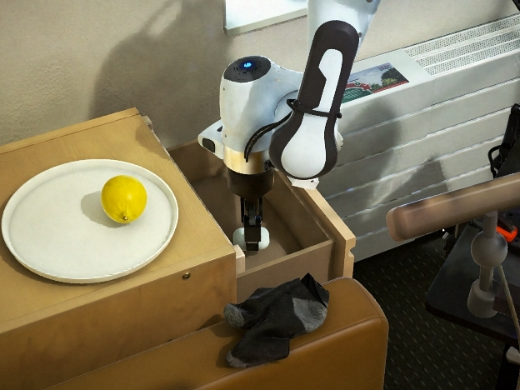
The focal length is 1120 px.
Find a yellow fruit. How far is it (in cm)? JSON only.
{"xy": [122, 200], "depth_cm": 164.8}
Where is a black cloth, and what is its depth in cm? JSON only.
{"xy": [277, 322], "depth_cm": 153.6}
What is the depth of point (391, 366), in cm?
242.2
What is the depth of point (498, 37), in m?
2.30
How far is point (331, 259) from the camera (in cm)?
181.4
